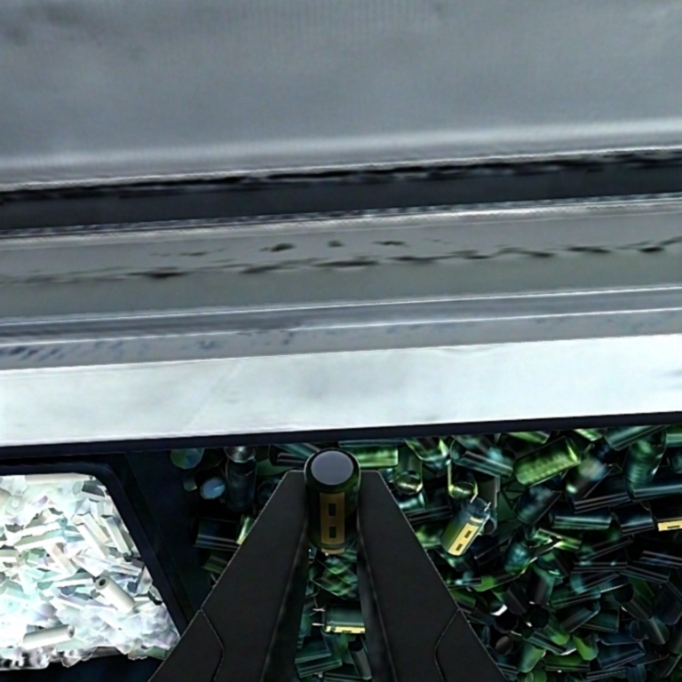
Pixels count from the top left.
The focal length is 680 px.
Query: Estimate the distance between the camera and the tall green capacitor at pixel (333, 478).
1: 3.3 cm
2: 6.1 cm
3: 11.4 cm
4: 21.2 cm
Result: 3: 11.4 cm
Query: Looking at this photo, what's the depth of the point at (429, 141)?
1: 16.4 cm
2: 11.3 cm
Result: 1: 16.4 cm
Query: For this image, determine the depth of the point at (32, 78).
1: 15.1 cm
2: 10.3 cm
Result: 1: 15.1 cm
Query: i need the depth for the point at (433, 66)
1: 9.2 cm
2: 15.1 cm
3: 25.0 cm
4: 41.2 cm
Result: 2: 15.1 cm
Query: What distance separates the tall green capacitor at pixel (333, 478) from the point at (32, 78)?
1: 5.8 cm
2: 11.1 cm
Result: 2: 11.1 cm
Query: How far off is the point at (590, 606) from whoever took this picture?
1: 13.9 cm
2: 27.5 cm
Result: 2: 27.5 cm
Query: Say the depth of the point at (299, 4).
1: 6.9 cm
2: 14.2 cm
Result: 2: 14.2 cm
